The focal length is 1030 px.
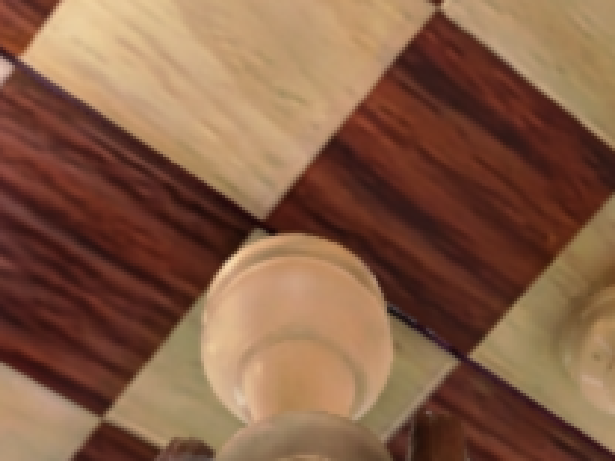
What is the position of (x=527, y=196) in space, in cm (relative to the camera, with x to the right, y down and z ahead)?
(2.5, -0.4, 11.5)

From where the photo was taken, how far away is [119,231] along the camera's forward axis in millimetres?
112

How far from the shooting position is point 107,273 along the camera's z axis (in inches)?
4.47

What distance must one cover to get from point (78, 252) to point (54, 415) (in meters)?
0.02

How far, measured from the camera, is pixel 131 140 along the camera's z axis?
10.8cm

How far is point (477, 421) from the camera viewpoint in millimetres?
127

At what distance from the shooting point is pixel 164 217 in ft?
0.37

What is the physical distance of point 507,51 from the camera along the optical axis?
107 mm

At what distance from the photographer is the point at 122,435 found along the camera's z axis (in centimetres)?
12.3

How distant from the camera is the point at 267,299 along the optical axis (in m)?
0.09

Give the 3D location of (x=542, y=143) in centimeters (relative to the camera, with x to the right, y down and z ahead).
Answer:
(2.6, -1.0, 11.2)

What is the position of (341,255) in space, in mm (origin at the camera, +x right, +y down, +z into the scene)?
(3, 2, 91)

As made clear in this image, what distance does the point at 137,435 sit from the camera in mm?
123
